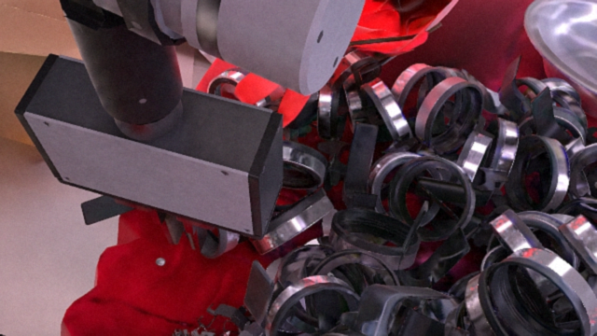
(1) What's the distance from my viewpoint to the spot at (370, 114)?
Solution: 64.2 centimetres.
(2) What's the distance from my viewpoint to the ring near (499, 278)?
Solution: 45.8 centimetres.
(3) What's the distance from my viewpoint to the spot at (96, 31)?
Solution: 27.2 centimetres.
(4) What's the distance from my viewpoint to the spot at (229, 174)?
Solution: 34.7 centimetres.
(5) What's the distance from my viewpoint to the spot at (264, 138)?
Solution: 35.4 centimetres.
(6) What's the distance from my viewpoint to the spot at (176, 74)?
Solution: 32.6 centimetres.
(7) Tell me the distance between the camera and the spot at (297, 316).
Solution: 48.2 centimetres.
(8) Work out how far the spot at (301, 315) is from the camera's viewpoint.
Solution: 47.8 centimetres.
